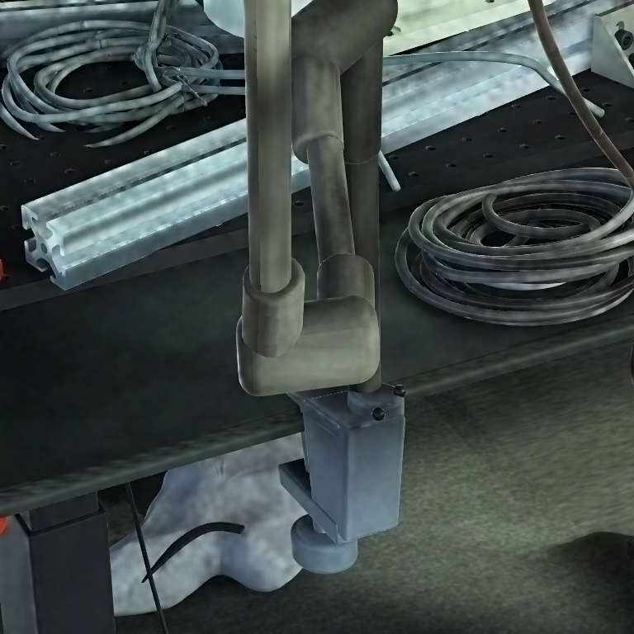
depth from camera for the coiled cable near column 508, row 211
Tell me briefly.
Looks like 1.15 meters.
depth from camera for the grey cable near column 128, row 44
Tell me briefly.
Looks like 1.31 meters.
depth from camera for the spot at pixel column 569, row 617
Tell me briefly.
Looks like 2.11 meters.
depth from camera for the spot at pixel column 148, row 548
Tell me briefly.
Looks like 2.08 meters.
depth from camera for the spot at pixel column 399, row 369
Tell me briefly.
Looks like 1.03 meters.
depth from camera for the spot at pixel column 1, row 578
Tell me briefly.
Looks like 1.41 meters.
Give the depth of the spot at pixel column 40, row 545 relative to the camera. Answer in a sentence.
I'd say 1.31 meters.
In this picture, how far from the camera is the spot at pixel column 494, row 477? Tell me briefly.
About 2.31 meters from the camera.
